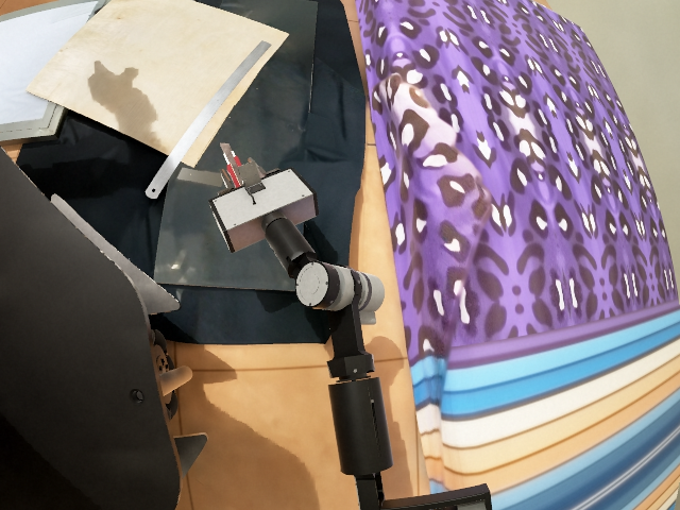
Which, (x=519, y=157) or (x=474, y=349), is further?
(x=519, y=157)

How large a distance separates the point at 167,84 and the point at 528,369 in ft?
2.83

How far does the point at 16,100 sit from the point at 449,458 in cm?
114.4

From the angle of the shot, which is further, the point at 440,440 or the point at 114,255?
the point at 440,440

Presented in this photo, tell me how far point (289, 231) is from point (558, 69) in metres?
0.88

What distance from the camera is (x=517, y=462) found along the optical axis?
18.06 inches

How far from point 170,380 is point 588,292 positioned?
71.2 cm

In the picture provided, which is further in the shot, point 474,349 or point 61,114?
point 61,114

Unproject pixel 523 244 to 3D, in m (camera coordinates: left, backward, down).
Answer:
(-0.319, -0.552, -0.018)

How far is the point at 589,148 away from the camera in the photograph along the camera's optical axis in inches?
26.91

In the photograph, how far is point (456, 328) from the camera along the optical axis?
1.621ft

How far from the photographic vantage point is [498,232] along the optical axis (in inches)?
21.46

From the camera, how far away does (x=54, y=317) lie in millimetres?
210

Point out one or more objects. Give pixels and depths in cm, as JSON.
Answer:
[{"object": "silver metal ruler", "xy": [190, 135], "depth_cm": 59.5}, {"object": "light plywood board", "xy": [120, 49], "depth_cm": 58.6}]

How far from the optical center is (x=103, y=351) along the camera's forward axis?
21.6 centimetres

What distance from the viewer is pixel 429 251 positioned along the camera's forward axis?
532 millimetres

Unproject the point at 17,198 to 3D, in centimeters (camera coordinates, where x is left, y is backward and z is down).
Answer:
(29.2, -21.9, -5.2)

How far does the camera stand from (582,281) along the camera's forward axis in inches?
22.59
